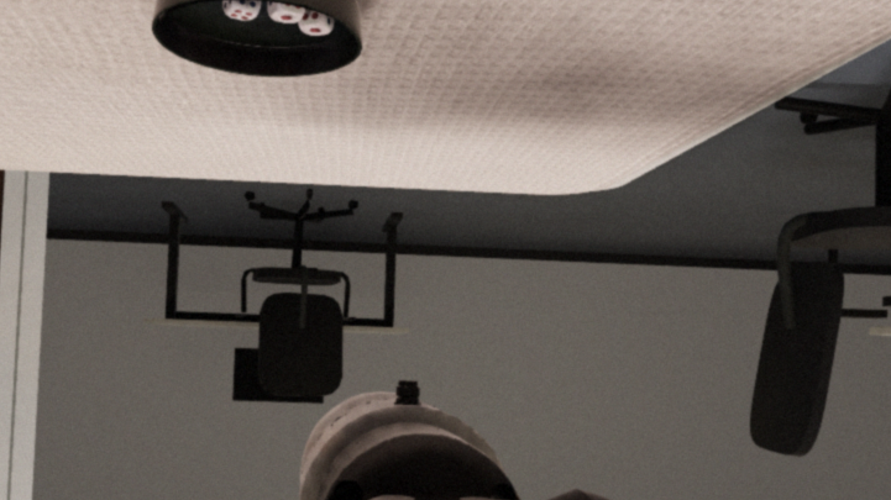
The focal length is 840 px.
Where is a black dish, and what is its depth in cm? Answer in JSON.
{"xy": [271, 45], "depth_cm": 36.6}
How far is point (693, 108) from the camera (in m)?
0.460
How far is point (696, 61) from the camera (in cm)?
38.9
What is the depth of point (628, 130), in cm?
51.0
